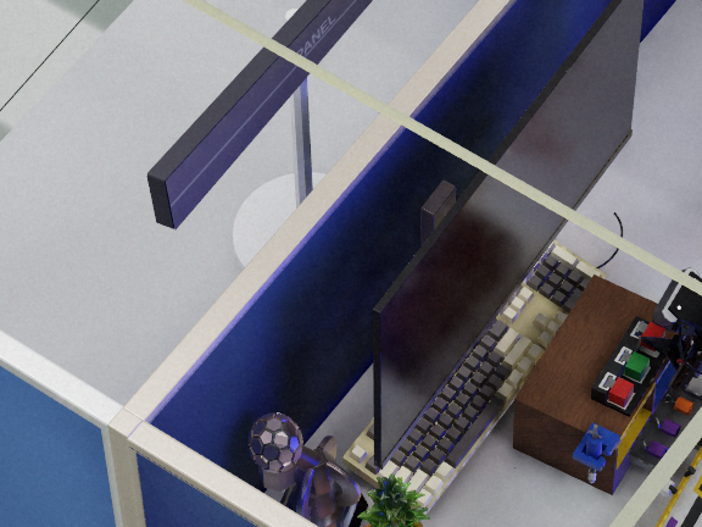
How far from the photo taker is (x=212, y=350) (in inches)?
163.42

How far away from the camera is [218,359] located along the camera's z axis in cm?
418.5

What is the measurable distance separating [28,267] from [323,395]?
472 mm

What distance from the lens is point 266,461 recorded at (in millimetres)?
4294

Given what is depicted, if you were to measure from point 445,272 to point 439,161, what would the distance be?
12.19 inches

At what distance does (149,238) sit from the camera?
477.1cm

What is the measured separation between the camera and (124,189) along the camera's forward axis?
4.82 meters

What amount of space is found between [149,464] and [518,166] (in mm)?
591

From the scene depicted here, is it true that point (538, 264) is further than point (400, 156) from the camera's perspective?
Yes

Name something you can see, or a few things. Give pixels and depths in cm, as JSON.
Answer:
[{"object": "monitor", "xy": [480, 262], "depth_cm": 432.2}]

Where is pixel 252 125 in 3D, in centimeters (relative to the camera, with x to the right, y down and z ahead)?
(-12.0, -16.9, 429.7)

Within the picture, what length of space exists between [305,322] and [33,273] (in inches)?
20.84

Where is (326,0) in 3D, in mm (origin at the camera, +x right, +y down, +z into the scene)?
(-31, -322, 4310)

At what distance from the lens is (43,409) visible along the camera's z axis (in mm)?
4164

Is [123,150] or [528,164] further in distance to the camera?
[123,150]

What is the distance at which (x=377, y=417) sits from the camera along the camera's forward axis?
168.03 inches

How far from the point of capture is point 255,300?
13.734ft

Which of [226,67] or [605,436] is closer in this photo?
[605,436]
